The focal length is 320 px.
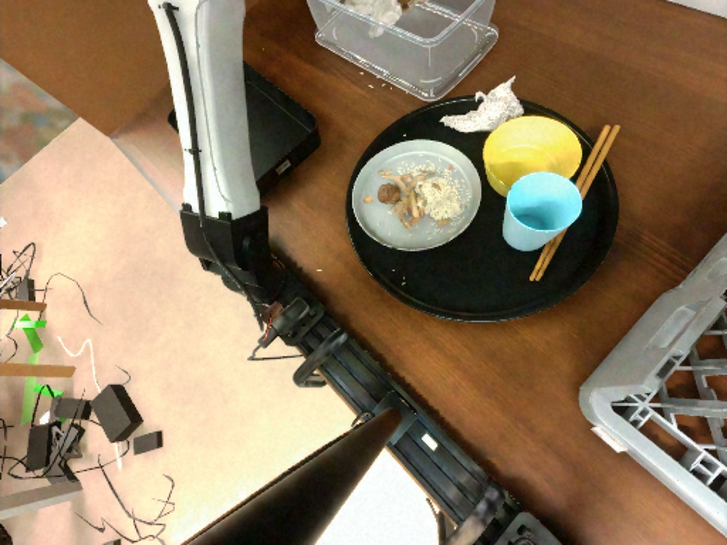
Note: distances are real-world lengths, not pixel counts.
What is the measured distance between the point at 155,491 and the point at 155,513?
65mm

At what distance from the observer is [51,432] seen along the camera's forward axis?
126.9 cm

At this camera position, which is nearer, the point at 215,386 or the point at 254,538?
the point at 254,538

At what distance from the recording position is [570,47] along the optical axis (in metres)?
0.532

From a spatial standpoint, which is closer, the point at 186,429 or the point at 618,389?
the point at 618,389

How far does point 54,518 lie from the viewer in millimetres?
1191

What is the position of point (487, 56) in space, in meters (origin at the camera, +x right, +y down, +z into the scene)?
(0.215, -0.375, 0.560)

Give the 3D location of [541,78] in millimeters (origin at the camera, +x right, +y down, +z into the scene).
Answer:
(289, -314, 523)

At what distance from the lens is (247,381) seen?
1219 millimetres

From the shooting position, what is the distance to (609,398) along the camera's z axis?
1.088ft

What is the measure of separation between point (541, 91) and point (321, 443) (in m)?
1.131

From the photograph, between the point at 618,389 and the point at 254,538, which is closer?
the point at 254,538

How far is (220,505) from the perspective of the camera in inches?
43.09

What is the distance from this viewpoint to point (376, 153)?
0.525 meters

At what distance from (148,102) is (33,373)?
1.245m

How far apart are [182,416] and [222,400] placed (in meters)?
0.168

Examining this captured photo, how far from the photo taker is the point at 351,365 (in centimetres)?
41.2
